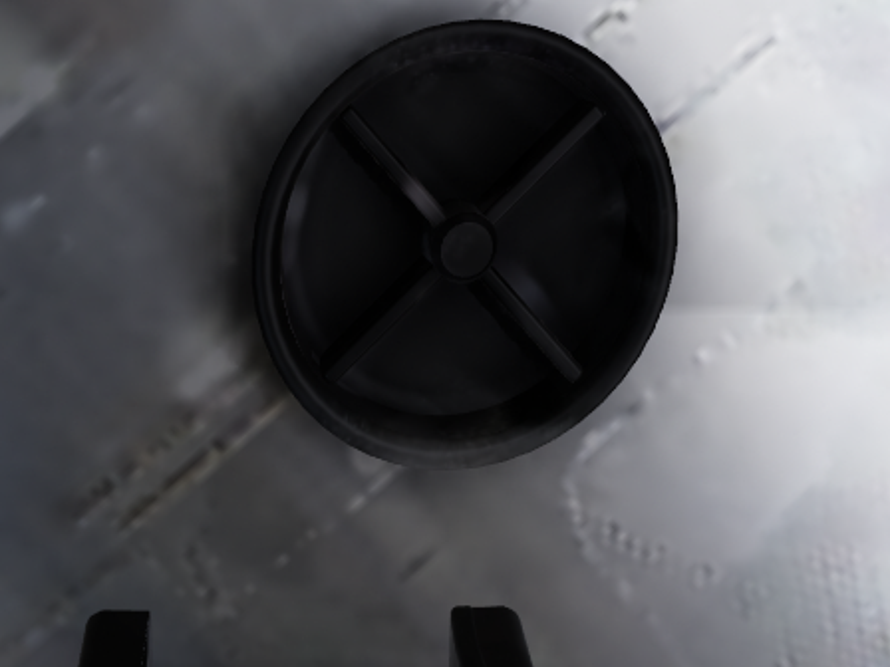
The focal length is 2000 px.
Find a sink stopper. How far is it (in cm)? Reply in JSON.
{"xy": [505, 179], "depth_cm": 40.3}
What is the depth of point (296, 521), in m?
0.42
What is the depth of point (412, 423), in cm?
40.6
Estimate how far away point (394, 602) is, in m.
0.43
